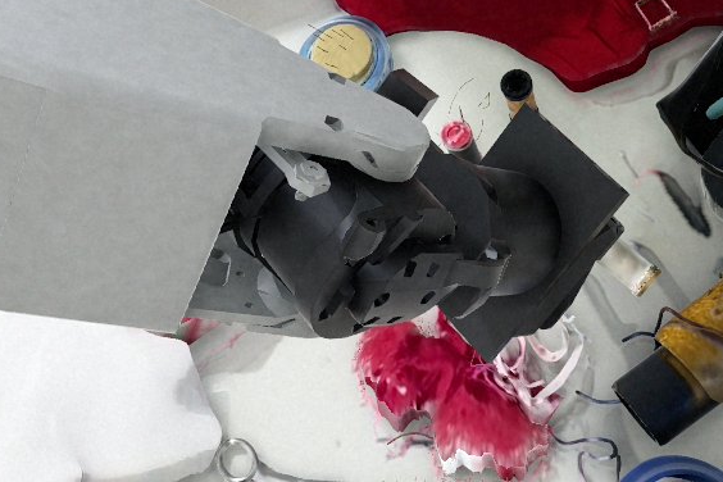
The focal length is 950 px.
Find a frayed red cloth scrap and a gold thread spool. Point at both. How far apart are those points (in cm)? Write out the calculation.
Frayed red cloth scrap: pixel (478, 436), depth ≈ 55.0 cm
Gold thread spool: pixel (651, 392), depth ≈ 51.2 cm
Gap across the image ≈ 9.7 cm
Depth gap = 55.0 - 51.2 = 3.8 cm
Straight-line distance = √(gap across the image² + depth gap²) = √(9.7² + 3.8²) = 10.4 cm
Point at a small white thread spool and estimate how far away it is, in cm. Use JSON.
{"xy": [633, 277], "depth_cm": 49.9}
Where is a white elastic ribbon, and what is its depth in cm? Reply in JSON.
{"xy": [556, 385], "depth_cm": 55.5}
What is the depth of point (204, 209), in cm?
28.8
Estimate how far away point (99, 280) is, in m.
0.295
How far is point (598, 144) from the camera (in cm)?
60.6
